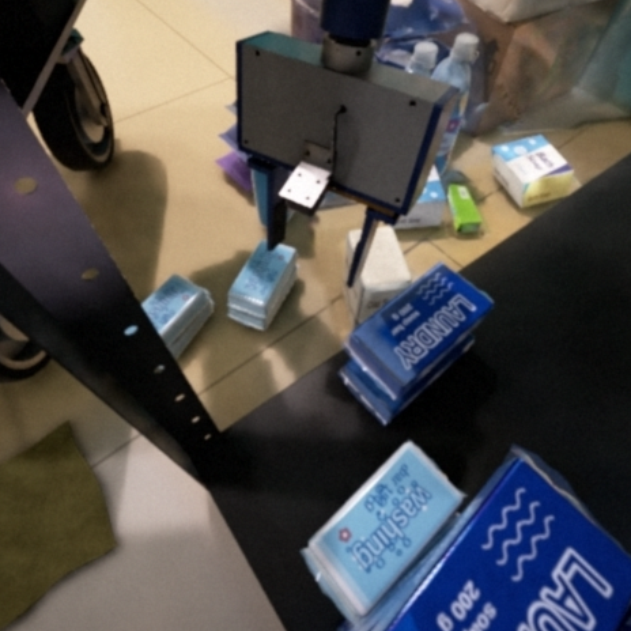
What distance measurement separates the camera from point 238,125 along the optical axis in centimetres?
32.8

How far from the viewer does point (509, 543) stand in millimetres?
187

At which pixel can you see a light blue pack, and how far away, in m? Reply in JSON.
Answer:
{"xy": [264, 282], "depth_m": 0.504}

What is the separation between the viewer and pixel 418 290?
37.3 cm

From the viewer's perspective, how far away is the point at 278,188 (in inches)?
14.59

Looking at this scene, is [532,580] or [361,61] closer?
[532,580]

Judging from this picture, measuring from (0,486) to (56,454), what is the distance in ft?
0.179

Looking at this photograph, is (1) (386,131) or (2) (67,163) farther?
(2) (67,163)

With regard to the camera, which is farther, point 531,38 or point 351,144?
point 531,38

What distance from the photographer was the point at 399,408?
0.376 meters

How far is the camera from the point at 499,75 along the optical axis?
2.108ft

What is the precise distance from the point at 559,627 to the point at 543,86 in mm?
859

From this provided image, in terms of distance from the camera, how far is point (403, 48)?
1.947 feet

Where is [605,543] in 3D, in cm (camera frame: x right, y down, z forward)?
(12.5, 9.7, 18.7)

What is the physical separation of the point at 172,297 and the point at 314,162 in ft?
0.862

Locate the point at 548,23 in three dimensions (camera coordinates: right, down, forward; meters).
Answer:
(0.359, -0.451, 0.617)

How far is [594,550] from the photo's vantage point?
0.610 ft

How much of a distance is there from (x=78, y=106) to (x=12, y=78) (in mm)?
266
